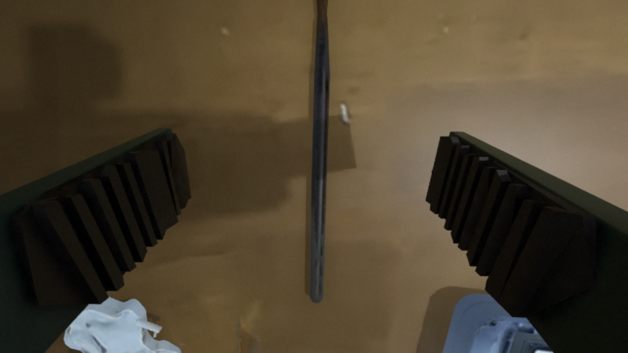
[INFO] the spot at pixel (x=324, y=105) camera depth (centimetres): 11.0
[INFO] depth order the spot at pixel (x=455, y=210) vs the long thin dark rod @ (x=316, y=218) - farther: long thin dark rod @ (x=316, y=218)
